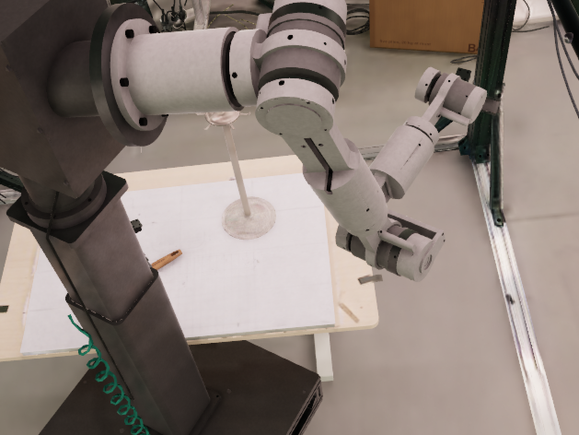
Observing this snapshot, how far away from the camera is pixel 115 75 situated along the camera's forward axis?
0.810 m

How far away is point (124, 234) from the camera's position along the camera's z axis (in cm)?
128.3

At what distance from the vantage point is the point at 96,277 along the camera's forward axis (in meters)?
1.255

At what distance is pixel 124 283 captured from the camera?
4.380 ft

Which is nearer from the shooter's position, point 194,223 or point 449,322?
point 194,223

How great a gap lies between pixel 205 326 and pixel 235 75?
108.4cm

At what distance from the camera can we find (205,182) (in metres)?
2.106

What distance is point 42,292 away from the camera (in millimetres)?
1891

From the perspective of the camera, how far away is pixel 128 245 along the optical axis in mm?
1305

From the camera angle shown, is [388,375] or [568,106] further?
[568,106]

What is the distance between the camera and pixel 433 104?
119.0 centimetres

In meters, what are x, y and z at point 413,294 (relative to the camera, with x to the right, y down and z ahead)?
(0.427, 0.264, 2.521)

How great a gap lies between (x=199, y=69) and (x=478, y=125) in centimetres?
211.2

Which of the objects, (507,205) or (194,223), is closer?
(194,223)

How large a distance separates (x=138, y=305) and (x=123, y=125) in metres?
0.620

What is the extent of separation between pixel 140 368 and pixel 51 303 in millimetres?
496

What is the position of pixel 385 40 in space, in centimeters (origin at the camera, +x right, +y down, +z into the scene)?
(42.9, -79.4, 331.1)
